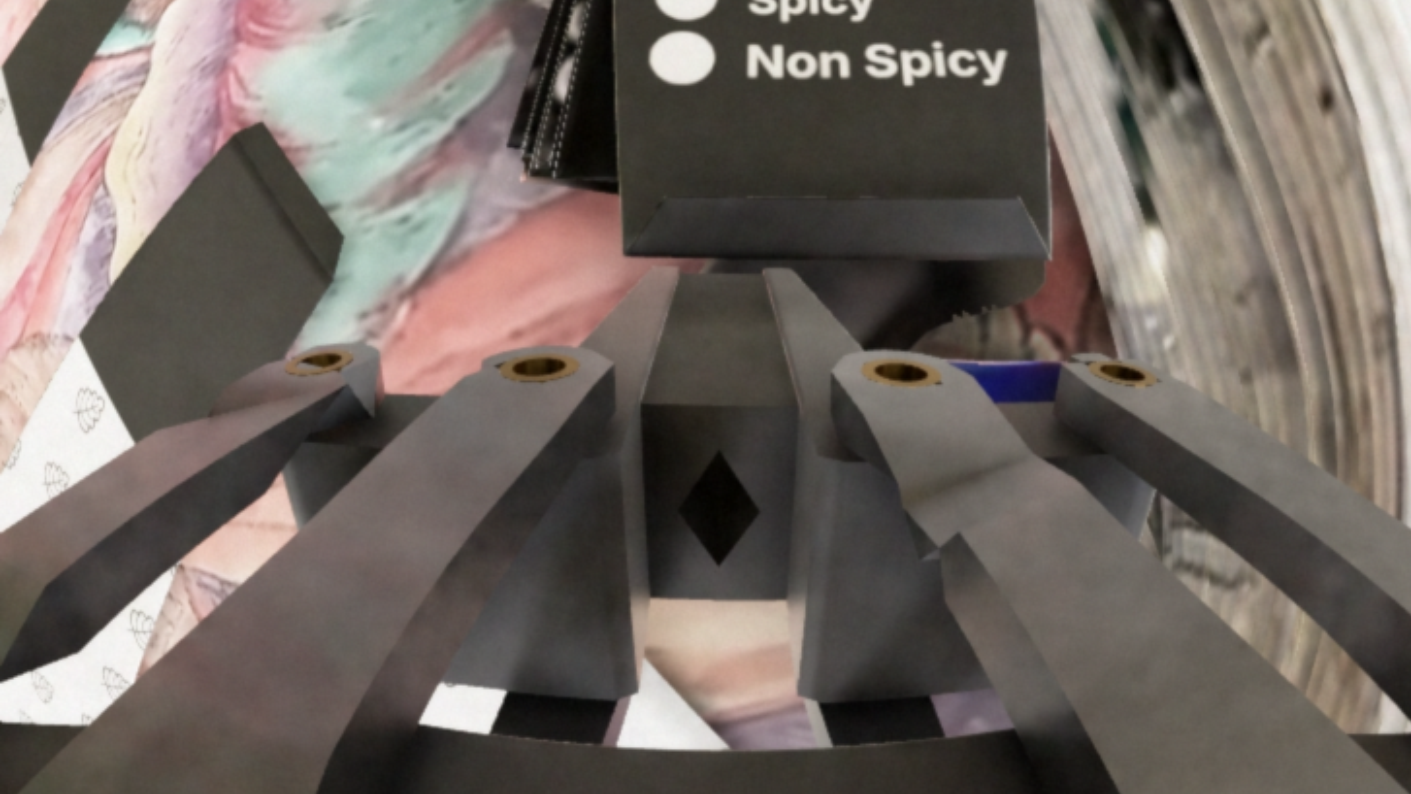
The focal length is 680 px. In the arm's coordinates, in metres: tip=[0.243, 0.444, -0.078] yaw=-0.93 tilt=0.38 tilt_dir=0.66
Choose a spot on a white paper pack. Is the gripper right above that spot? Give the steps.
White paper pack: at (65, 37)
Spot straight below the gripper: (721, 345)
Error right in the image: about -0.232 m
Error up in the image: about 0.103 m
Image right, in the arm's axes = (cos(yaw), sin(yaw)) = (cos(-0.93), sin(-0.93)) = (0.598, -0.802)
Image up, in the arm's axes = (-sin(yaw), cos(yaw)) = (0.802, 0.598)
Move = error right * image right + error up * image up = -0.232 * (0.598, -0.802) + 0.103 * (0.802, 0.598) = (-0.056, 0.248) m
Target = tip + move = (0.243, 0.444) + (-0.056, 0.248) = (0.187, 0.692) m
Distance to move = sqrt((-0.056)^2 + 0.248^2) = 0.254 m
Lined up (within 0.02 m)? 0.254 >= 0.02, so no
